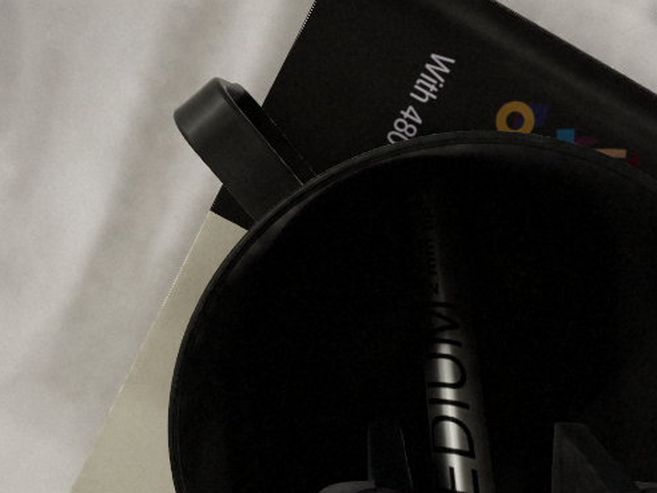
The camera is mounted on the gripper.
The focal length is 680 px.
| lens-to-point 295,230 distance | 21.3 centimetres |
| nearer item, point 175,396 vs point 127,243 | point 175,396 |
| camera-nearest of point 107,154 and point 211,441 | point 211,441 |
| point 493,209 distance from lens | 21.6 centimetres |
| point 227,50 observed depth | 24.6 centimetres |
